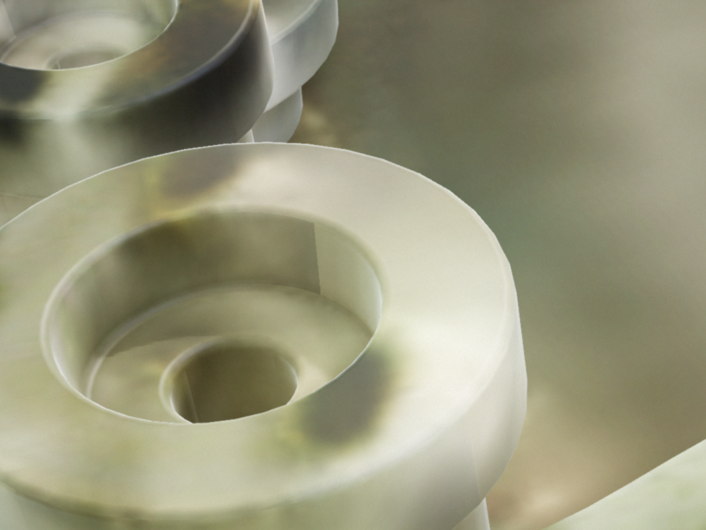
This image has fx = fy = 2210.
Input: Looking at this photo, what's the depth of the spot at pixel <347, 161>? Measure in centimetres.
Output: 40.0 cm
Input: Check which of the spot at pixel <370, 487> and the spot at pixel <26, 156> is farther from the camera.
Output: the spot at pixel <26, 156>
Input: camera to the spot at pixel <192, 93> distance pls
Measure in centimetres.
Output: 45.0 cm
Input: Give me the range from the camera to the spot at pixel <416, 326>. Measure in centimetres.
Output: 36.1 cm
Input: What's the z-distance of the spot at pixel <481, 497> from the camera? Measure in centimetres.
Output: 35.9 cm
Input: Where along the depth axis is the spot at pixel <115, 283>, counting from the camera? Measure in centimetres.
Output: 39.3 cm
